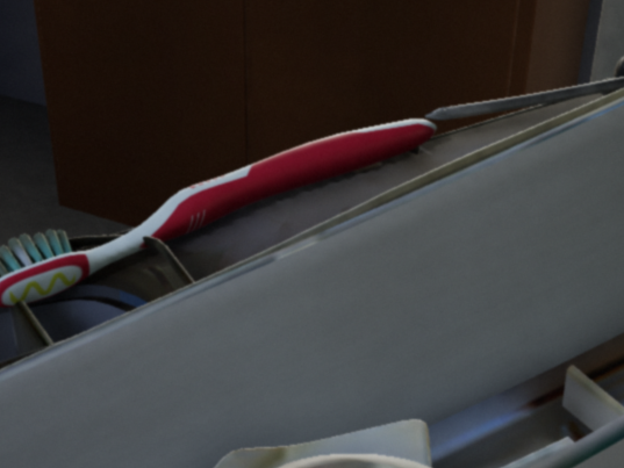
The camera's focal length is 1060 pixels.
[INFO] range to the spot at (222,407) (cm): 20.1
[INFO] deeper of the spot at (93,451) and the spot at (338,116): spot at (338,116)
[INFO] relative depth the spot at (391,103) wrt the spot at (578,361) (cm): 191.8
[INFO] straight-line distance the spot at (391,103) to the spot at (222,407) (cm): 197.9
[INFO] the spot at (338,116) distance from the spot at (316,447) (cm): 208.1
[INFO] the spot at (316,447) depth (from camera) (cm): 16.1
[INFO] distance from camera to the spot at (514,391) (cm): 22.5
